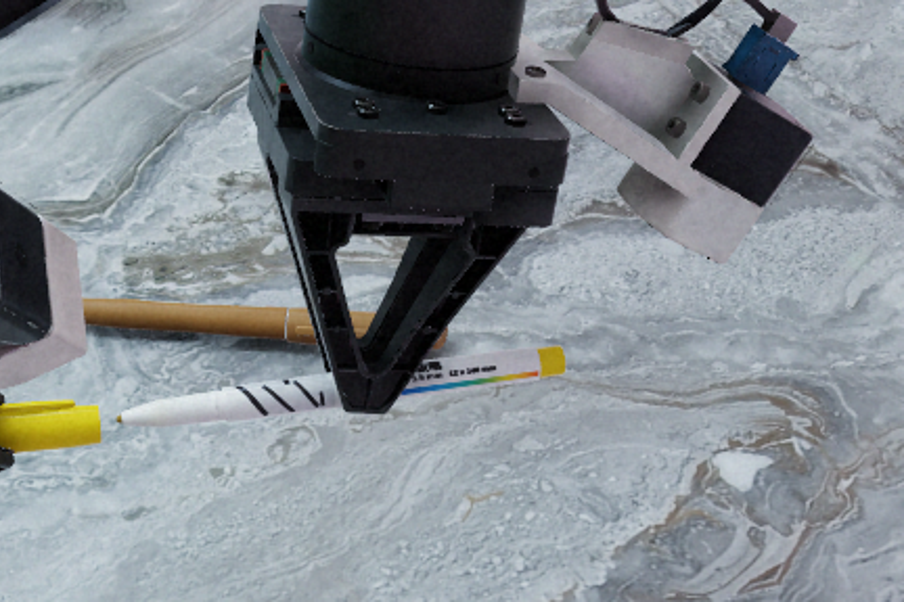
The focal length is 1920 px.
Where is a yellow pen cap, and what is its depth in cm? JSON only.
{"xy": [55, 431], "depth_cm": 53.2}
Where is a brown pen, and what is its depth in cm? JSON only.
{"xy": [99, 312], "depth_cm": 71.3}
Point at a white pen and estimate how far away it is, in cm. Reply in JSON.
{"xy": [268, 402], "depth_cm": 54.3}
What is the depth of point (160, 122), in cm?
82.5
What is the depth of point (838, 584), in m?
0.640
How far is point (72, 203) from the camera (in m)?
0.778
